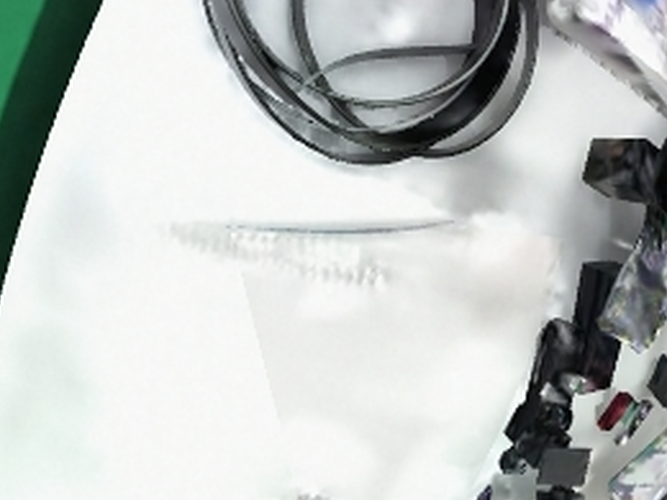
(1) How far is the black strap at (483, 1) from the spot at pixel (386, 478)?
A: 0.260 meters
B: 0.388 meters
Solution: B
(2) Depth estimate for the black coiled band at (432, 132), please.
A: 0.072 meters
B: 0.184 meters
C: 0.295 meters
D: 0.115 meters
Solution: C
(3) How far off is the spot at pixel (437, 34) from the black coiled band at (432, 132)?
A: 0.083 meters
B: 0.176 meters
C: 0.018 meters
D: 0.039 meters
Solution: A
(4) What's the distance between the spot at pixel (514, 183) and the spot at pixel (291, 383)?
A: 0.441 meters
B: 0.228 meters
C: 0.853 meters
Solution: B
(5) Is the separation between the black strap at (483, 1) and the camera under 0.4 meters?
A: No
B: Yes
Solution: B
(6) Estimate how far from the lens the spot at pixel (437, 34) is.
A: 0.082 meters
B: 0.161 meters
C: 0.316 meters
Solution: C
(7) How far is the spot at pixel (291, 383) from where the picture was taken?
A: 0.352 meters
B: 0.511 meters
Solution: A
